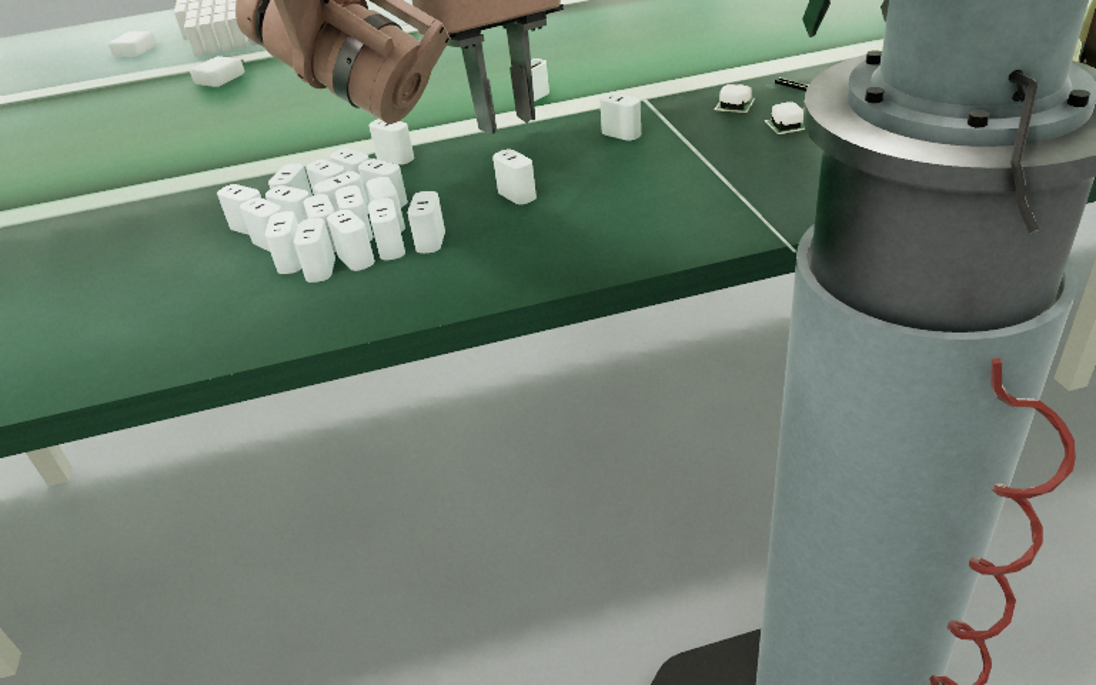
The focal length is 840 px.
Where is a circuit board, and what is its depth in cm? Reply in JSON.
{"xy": [741, 97], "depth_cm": 97.3}
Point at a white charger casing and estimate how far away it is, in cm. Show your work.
Position in the image: (511, 179)
Edge pixels: (511, 149), (517, 203)
Apparent span = √((517 - 511)² + (203 - 149)²) = 54 px
Actual span ≈ 5.6 cm
Depth = focal length · actual span / apparent span = 840 · 5.6 / 54 = 87.1 cm
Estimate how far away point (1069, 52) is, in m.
0.455
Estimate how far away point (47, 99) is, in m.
1.269
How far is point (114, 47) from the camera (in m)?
1.388
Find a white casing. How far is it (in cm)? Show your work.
Position in the image: (387, 243)
Edge pixels: (379, 200), (393, 258)
Apparent span = √((393 - 379)² + (258 - 200)²) = 60 px
Actual span ≈ 5.8 cm
Depth = focal length · actual span / apparent span = 840 · 5.8 / 60 = 81.2 cm
